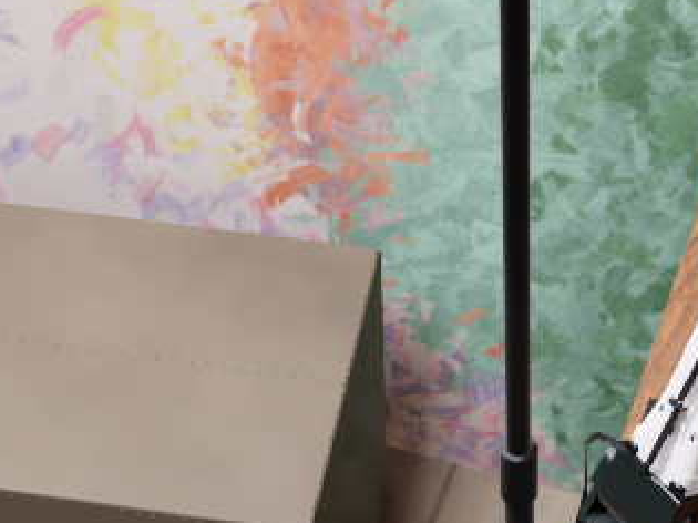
Estimate how far from the lens the box at (111, 519) is. Answer in m. Just the number. 2.35
At what distance from the camera does the spot at (47, 185) appear in m? Just the number. 2.75
How far is the spot at (357, 484) from me, looking through this camera in m? Just the number. 2.59
